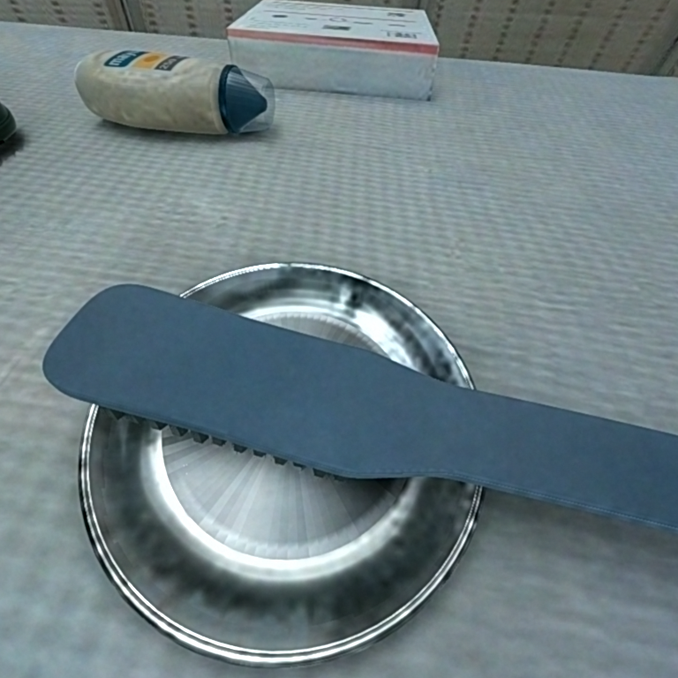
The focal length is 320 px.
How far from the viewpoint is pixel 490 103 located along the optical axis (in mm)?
333

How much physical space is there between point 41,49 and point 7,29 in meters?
0.125

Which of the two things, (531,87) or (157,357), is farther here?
(531,87)

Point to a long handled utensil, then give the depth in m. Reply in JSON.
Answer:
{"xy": [440, 434], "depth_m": 0.092}

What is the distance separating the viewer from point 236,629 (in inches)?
3.18

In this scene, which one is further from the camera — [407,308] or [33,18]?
[33,18]

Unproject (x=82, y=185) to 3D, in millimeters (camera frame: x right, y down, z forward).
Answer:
(-174, -103, 196)

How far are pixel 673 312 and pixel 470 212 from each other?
0.116 meters

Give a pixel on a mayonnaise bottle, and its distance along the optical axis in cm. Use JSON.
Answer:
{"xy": [136, 90], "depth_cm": 21.3}

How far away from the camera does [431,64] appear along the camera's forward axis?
301 mm

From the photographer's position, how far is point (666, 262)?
20.4 cm

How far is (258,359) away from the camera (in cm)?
9.3

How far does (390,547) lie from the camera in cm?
10.0

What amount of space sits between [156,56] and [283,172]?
0.141 m

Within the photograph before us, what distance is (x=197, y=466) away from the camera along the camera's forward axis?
108mm

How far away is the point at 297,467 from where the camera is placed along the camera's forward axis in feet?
0.368

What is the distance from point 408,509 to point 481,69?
51.1 cm

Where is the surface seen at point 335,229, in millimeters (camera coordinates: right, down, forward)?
(-4, -67, 193)

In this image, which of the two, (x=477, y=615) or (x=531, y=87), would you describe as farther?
(x=531, y=87)

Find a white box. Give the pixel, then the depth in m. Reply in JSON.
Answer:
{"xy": [268, 38], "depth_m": 0.286}
